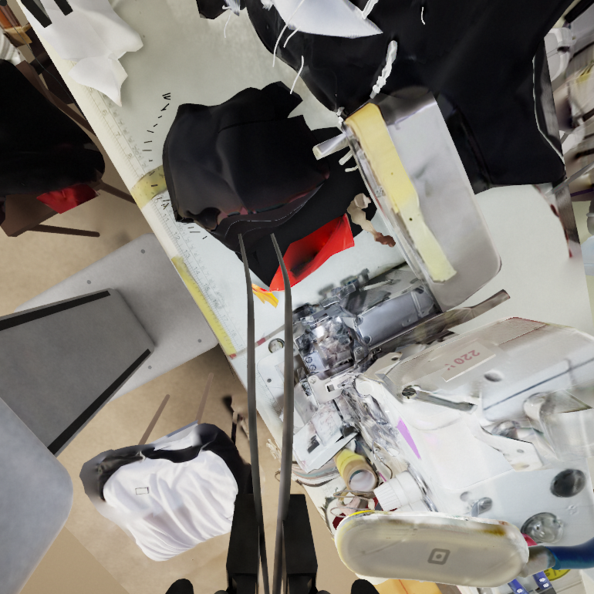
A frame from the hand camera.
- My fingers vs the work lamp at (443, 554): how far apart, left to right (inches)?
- About 2.8 in to the right.
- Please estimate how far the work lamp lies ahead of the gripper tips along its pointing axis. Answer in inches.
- About 0.5 in.
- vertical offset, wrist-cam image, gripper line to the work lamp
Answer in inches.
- Go 1.5 in down.
